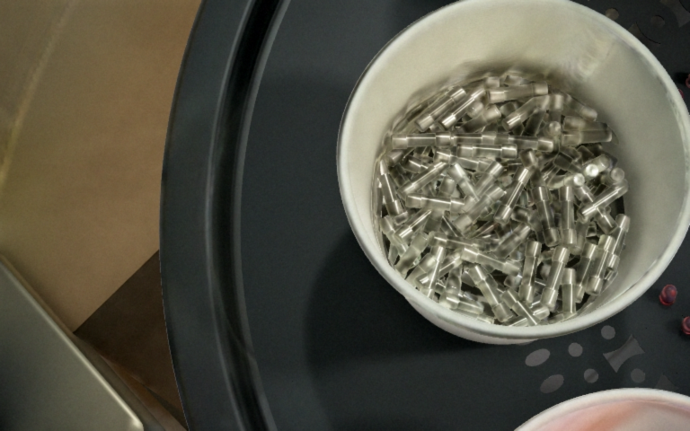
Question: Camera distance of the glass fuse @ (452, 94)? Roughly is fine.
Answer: 47 cm

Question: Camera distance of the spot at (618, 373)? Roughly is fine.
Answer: 48 cm

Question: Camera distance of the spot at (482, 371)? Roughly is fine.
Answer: 49 cm

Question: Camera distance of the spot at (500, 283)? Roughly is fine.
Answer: 47 cm

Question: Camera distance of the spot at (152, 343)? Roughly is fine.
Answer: 94 cm

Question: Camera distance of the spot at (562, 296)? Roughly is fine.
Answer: 45 cm

